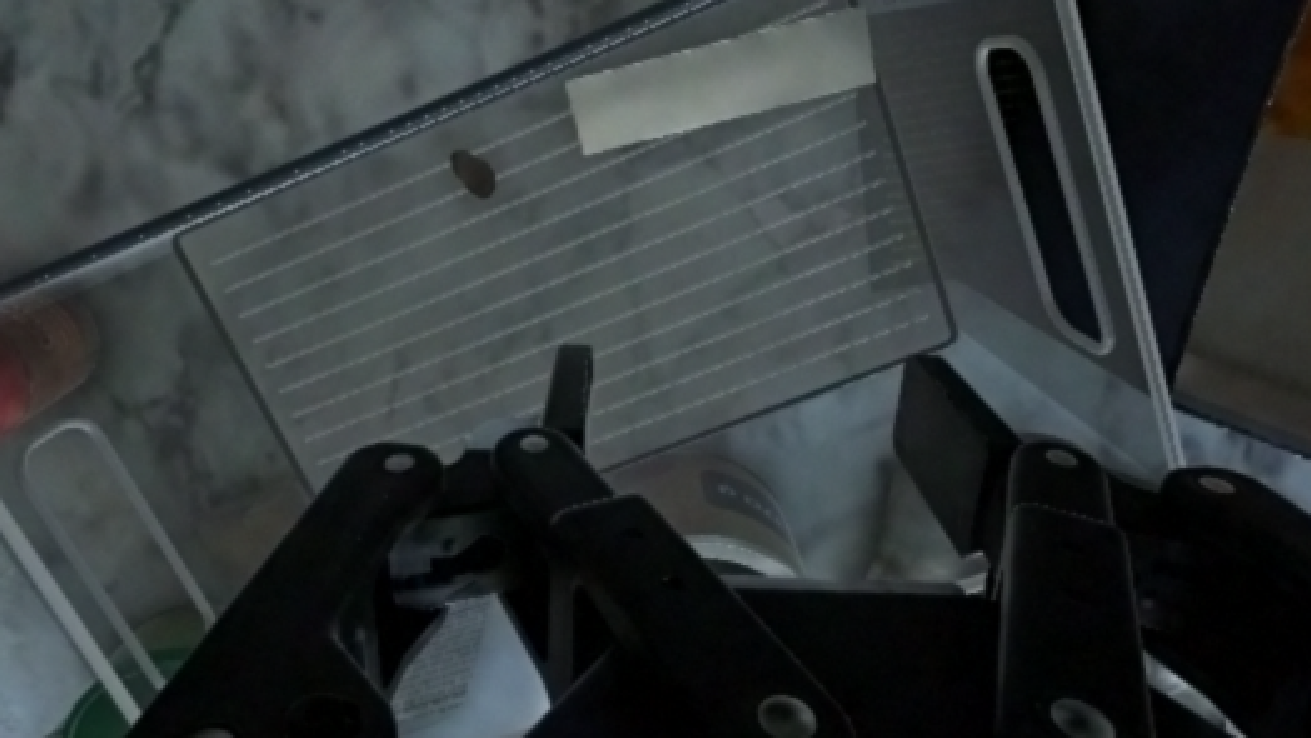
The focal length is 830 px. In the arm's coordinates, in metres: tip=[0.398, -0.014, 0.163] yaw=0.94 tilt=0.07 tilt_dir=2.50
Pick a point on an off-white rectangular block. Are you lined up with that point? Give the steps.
Off-white rectangular block: at (826, 63)
Spot straight below the gripper: (684, 247)
Gap right in the picture ≈ 0.039 m
Gap up in the picture ≈ 0.064 m
Picture right, in the arm's axes = (cos(yaw), sin(yaw)) = (cos(0.94), sin(0.94)) = (0.590, 0.808)
Picture up, in the arm's axes = (-sin(yaw), cos(yaw)) = (-0.808, 0.590)
Move = gap right · picture right + gap up · picture up = 0.039 · (0.590, 0.808) + 0.064 · (-0.808, 0.590) = (-0.029, 0.069) m
New position = tip + move = (0.398, -0.014) + (-0.029, 0.069) = (0.369, 0.055) m
Distance to move = √((-0.029)² + 0.069²) = 0.075 m
Lined up (within 0.02 m)? 0.075 ≥ 0.02, so no
